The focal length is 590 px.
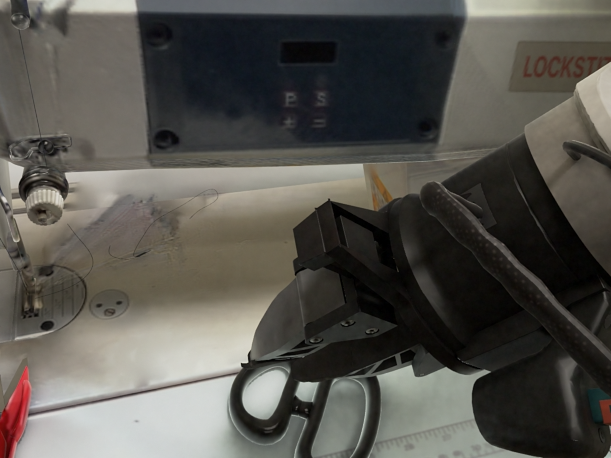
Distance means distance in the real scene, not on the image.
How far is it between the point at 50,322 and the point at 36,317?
0.01 meters

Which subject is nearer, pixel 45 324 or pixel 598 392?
pixel 598 392

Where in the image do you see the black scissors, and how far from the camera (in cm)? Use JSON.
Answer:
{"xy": [251, 424], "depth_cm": 33.5}

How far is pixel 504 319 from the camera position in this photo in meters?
0.21

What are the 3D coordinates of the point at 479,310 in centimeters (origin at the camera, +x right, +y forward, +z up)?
(6.3, 21.4, -2.9)

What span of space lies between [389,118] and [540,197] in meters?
0.13

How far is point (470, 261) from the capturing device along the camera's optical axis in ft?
0.69

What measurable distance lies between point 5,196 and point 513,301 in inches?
11.65

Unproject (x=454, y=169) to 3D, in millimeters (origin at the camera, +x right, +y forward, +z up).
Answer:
(91, 361, 36)

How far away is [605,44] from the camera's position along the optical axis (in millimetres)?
311

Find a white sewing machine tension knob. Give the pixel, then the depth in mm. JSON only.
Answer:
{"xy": [54, 201], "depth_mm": 282}

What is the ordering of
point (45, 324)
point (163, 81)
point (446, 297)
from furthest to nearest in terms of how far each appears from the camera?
1. point (45, 324)
2. point (163, 81)
3. point (446, 297)

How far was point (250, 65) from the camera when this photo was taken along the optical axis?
278mm

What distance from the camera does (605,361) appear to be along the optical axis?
0.494 ft

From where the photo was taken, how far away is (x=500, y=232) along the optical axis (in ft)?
0.67

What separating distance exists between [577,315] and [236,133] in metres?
0.18

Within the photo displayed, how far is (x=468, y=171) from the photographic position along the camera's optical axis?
0.23m

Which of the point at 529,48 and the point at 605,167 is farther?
the point at 529,48

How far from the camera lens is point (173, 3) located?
256 millimetres
